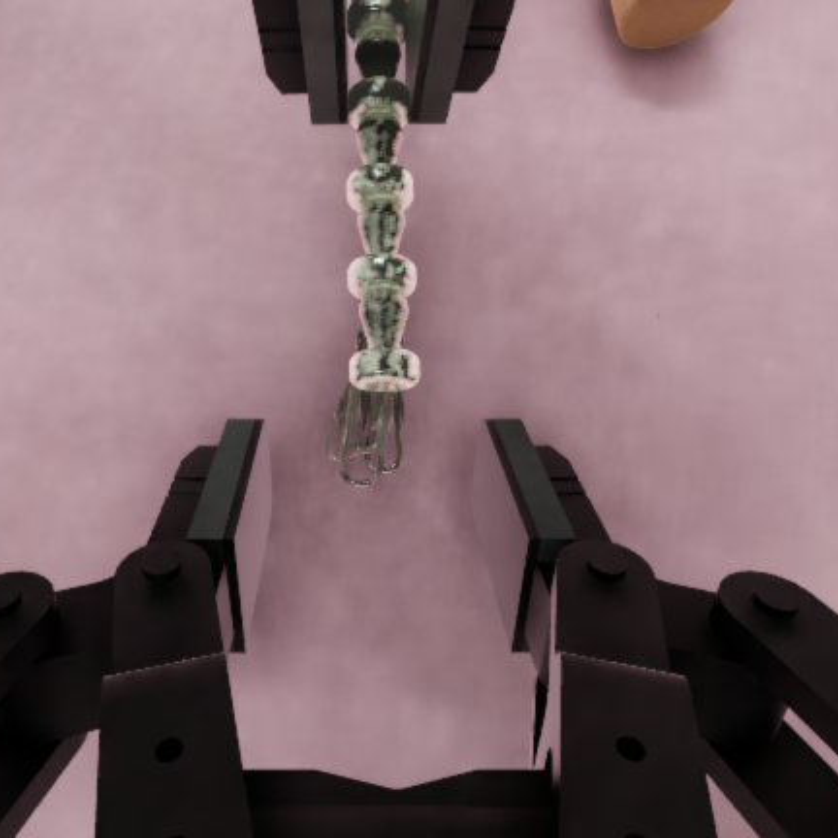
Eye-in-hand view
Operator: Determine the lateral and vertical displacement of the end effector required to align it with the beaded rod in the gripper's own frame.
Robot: Right by 1 millimeter / up by 48 millimeters
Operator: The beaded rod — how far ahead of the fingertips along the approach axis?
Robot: Approx. 14 millimeters
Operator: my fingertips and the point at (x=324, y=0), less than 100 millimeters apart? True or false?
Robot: True
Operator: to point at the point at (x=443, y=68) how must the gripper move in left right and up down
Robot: Right by 10 millimeters / up by 66 millimeters
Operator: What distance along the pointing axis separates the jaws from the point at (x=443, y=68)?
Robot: Approx. 17 millimeters
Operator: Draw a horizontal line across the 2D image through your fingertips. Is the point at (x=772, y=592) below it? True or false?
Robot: True
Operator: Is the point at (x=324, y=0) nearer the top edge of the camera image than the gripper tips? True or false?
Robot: True
